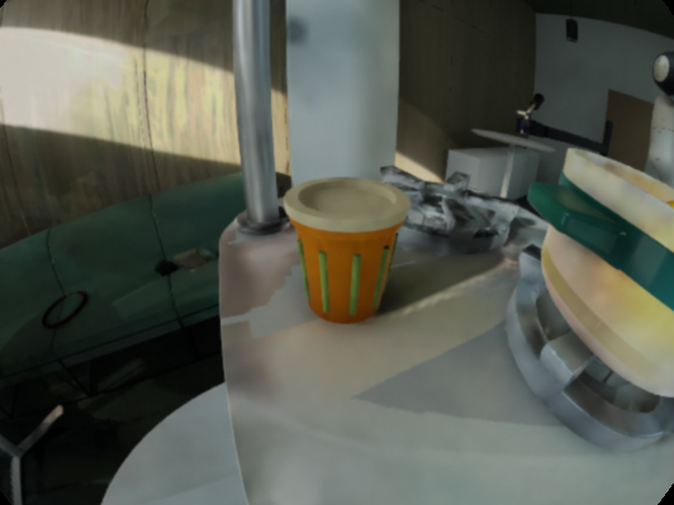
Q1. Give the depth of the cream pot located at <602, 268> relative to the camera.
(a) 6.2 cm
(b) 3.8 cm
A1. (a)

Q2. Give the depth of the point at <579, 253> relative to the camera.
(a) 2.5 cm
(b) 3.6 cm
(c) 7.3 cm
(d) 5.1 cm
A2. (c)

Q3. Give the depth of the orange tub located at <346, 281> relative to the camera.
(a) 11.1 cm
(b) 5.8 cm
A3. (a)

Q4. Give the depth of the point at <326, 363> relative to the camera.
(a) 10.8 cm
(b) 7.4 cm
A4. (a)

Q5. Give the depth of the point at <508, 446> relative to the camera.
(a) 4.7 cm
(b) 7.1 cm
A5. (b)

Q6. Give the depth of the point at <337, 410> relative to the camera.
(a) 4.4 cm
(b) 2.2 cm
(c) 9.0 cm
(d) 18.4 cm
A6. (c)

Q7. Which of the point at <275, 425> or the point at <269, 325> is the shorter distance from the camera?
(a) the point at <275, 425>
(b) the point at <269, 325>
A7. (a)

Q8. From the camera, how far is the point at <480, 241>?
(a) 28.5 cm
(b) 17.7 cm
A8. (b)

